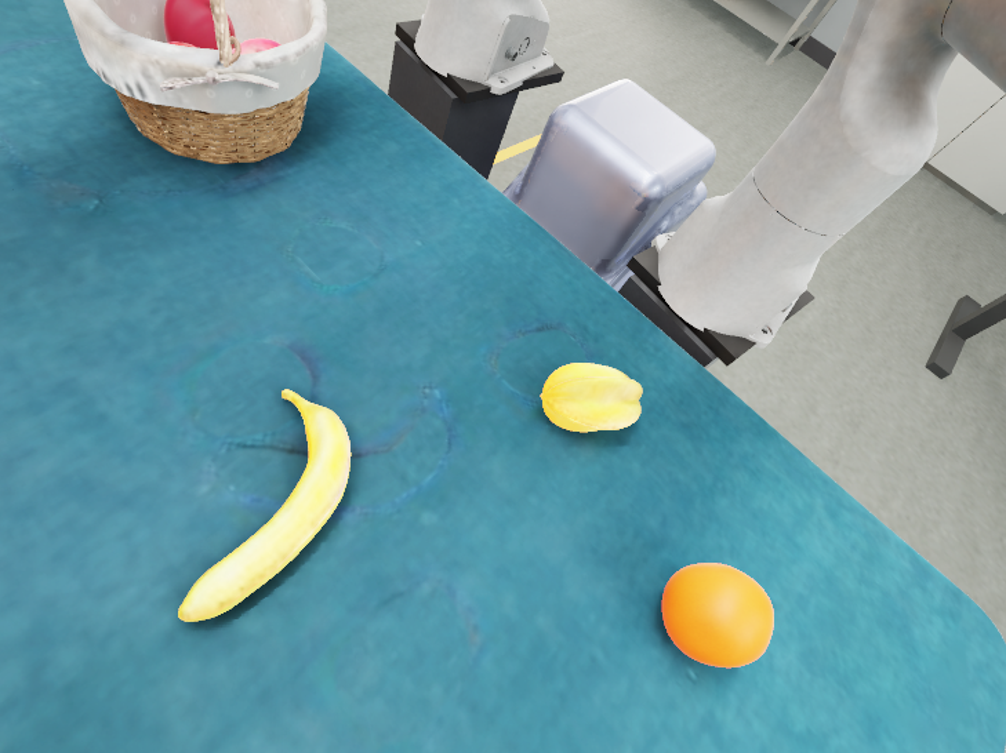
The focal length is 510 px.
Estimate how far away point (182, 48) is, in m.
0.449
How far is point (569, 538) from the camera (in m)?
0.441
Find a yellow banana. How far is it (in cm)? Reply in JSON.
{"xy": [316, 502], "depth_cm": 37.1}
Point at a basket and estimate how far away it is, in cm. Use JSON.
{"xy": [146, 79], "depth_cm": 45.7}
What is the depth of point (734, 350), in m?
0.583
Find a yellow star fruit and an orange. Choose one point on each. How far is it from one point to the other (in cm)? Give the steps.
Yellow star fruit: pixel (577, 384), depth ≈ 44.9 cm
Orange: pixel (707, 622), depth ≈ 36.8 cm
Offset in the image plane ≈ 19.2 cm
Depth offset = 44.9 − 36.8 = 8.1 cm
Straight-line distance = √(offset in the image plane² + depth offset²) = √(19.2² + 8.1²) = 20.8 cm
